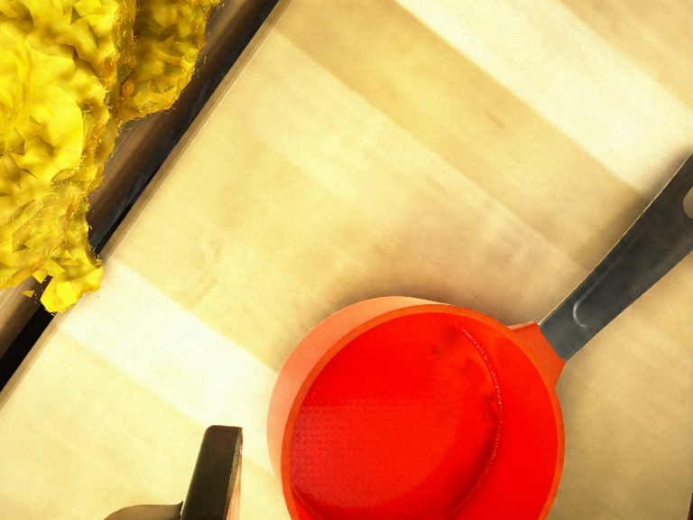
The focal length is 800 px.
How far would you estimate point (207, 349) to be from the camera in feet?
0.768

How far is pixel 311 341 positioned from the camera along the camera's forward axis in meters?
0.209

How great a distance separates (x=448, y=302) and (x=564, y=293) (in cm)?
3.4

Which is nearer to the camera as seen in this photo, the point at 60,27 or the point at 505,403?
the point at 60,27

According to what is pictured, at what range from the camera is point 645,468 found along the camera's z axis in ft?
0.799

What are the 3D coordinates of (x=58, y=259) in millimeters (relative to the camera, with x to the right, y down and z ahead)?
(-80, 0, 222)

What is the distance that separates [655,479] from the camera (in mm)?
244

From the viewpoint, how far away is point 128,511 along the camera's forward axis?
0.397 feet

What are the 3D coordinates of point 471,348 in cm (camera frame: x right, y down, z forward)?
(3.6, 2.5, 23.2)

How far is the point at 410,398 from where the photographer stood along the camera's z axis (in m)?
0.228

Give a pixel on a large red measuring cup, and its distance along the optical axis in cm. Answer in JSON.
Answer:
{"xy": [484, 440], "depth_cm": 23.4}

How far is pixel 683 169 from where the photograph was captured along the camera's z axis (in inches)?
8.66

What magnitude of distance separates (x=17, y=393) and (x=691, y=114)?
210 mm

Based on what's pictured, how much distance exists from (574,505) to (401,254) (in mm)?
95

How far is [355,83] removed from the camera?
221 millimetres

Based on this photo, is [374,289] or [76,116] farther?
[374,289]

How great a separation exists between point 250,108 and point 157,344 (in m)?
0.073

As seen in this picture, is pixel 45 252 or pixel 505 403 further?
pixel 505 403
